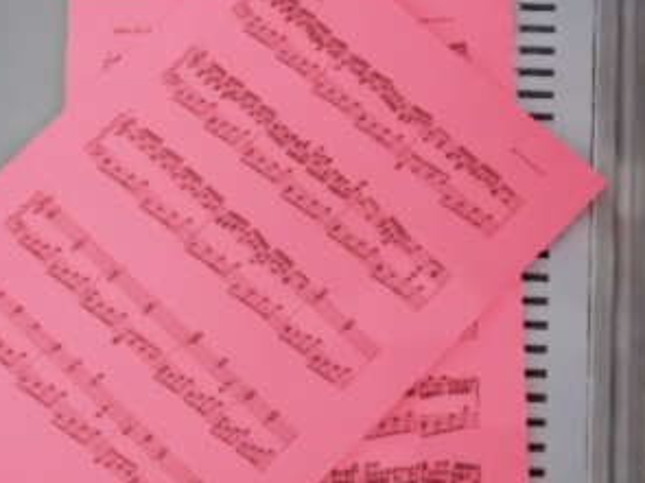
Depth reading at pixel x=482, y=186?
98.1 cm.
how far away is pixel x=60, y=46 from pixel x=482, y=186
21.3 cm.
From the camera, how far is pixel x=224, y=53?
101.7 cm.
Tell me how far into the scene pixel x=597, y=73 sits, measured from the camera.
99.4 cm.
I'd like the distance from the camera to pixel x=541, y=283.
96.7 cm.
